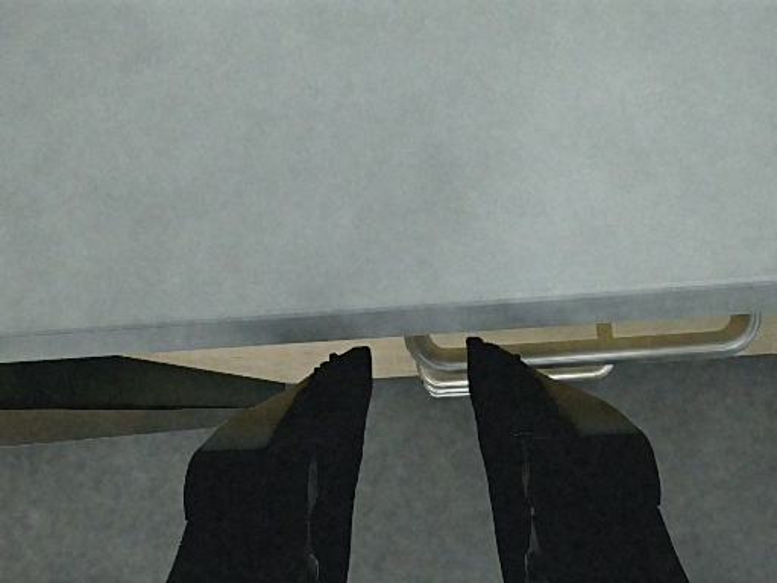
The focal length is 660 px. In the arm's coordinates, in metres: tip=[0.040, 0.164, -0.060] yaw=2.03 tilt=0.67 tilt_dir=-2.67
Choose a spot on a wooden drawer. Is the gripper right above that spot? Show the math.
Wooden drawer: at (598, 348)
Spot straight below the gripper: (419, 353)
Offset right in the picture ≈ 0.051 m
Offset up in the picture ≈ -0.001 m
Picture right, in the arm's axes = (cos(yaw), sin(yaw)) = (cos(2.03), sin(2.03)) = (-0.443, 0.896)
Picture up, in the arm's axes = (-sin(yaw), cos(yaw)) = (-0.896, -0.443)
Move = offset right * picture right + offset up * picture up = 0.051 * (-0.443, 0.896) + (-0.001) * (-0.896, -0.443) = (-0.022, 0.046) m
Goal = tip + move = (0.040, 0.164) + (-0.022, 0.046) = (0.018, 0.210) m
Length of the move = sqrt((-0.022)^2 + 0.046^2) = 0.051 m
Lined up (within 0.02 m)? 0.051 >= 0.02, so no
